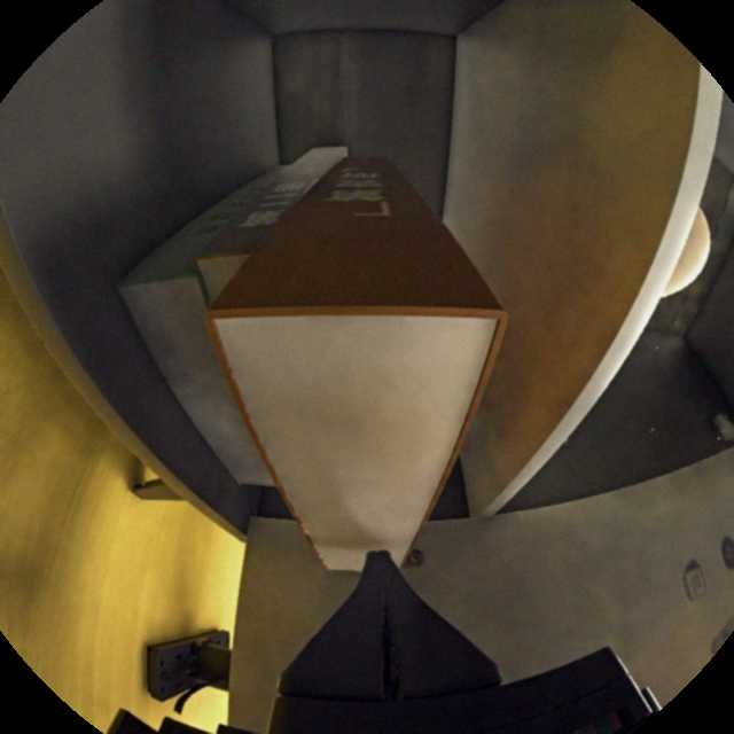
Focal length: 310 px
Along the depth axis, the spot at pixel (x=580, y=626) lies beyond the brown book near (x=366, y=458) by 7.2 cm.
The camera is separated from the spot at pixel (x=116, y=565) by 17.7 cm.
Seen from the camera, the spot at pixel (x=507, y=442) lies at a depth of 18.0 cm.
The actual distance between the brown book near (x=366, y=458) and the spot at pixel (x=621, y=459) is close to 36.4 cm.
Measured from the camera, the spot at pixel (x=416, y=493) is 7.4 cm away.
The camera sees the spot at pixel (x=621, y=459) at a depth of 26.3 cm.
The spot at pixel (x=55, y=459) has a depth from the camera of 14.0 cm.
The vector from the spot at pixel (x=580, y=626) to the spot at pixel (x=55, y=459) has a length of 40.9 cm.
